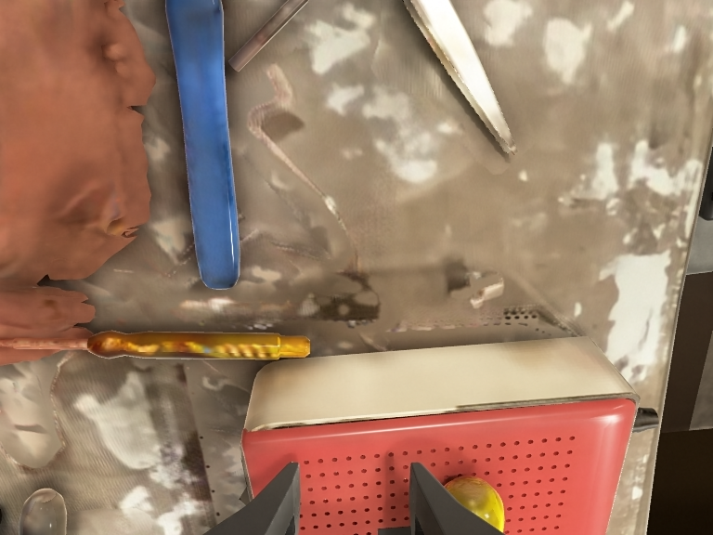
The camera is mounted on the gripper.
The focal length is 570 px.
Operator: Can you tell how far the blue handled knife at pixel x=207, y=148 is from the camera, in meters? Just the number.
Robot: 0.187
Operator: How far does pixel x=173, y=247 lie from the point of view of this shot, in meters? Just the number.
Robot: 0.215
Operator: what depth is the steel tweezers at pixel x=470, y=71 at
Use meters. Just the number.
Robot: 0.183
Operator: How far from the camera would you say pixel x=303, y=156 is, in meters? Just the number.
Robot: 0.201
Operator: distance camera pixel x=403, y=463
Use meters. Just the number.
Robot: 0.212
